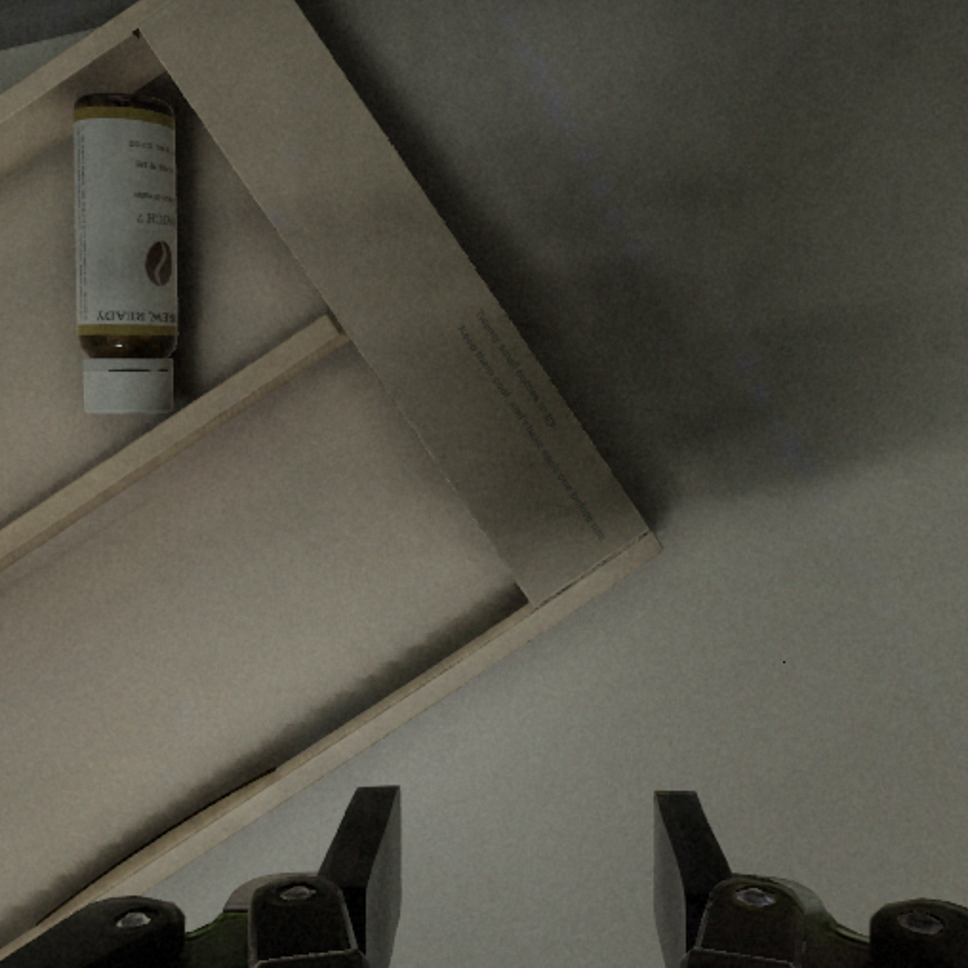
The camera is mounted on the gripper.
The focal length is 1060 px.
For the white bottle located at (122, 134), the width is 2.3cm.
The overall length of the white bottle located at (122, 134) works out to 6.7cm.
